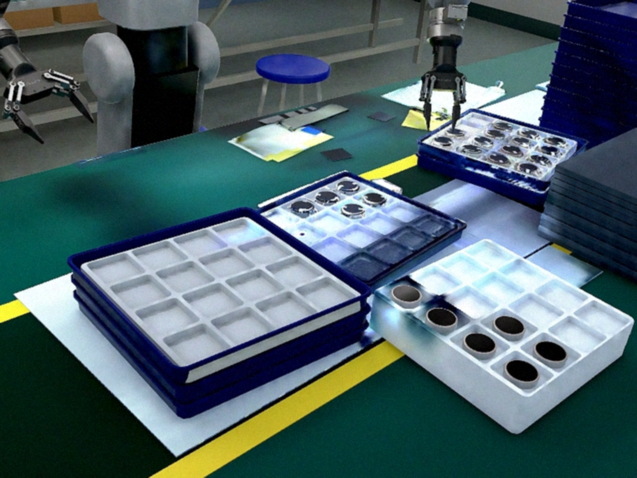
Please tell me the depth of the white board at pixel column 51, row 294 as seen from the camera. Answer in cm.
104
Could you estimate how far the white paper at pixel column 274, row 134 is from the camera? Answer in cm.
162
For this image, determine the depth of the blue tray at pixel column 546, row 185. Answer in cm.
138
